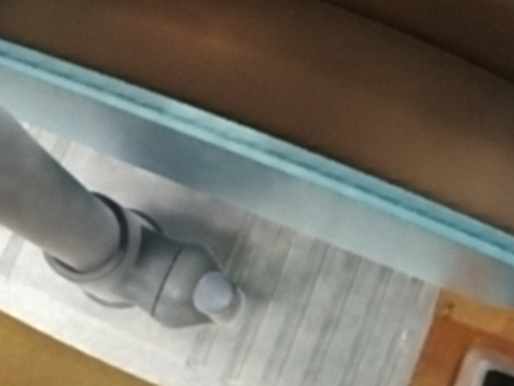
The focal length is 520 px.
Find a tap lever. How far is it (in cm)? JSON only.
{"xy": [178, 304], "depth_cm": 19.1}
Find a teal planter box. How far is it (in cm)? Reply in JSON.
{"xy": [131, 12], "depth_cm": 17.2}
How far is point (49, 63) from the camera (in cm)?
11.2
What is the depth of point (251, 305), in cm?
25.1
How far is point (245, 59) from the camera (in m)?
0.167
